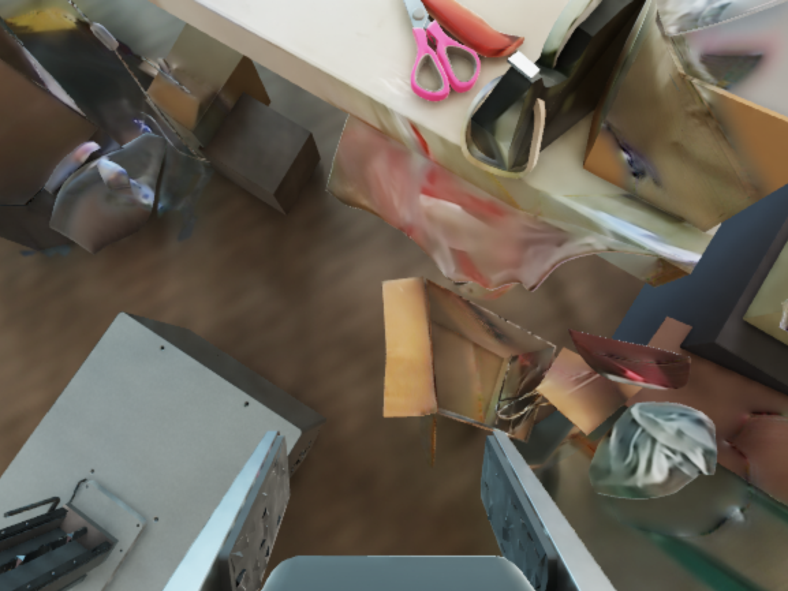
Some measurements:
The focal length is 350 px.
Determine the displacement, expressed in the gripper frame, that brings the fingertips to the cardboard box at (667, 137). Use centimeters.
=> right 27 / up 16 / forward 27
In the image, to point at the spot at pixel (740, 182), up or down for the end effector?
=> up
how far do my fingers have to go to hit the spot at pixel (758, 156), each way
Use centimeters.
=> right 33 / up 13 / forward 24
Going 50 cm along the direction the fingers point: short of the spot at pixel (740, 182) still?
=> nope
Q: lateral offset of the spot at pixel (740, 182) from the end effector's fingertips. Use centimeters.
=> right 34
